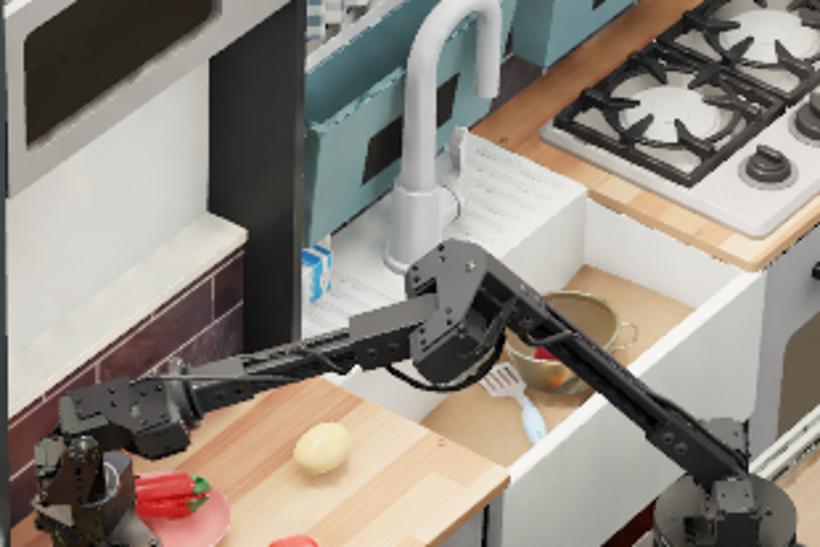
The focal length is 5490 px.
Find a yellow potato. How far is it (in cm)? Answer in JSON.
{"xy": [321, 453], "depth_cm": 399.0}
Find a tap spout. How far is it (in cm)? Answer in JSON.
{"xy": [419, 80], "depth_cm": 410.4}
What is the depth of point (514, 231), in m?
4.256
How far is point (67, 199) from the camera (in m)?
3.894
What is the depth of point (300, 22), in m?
3.907
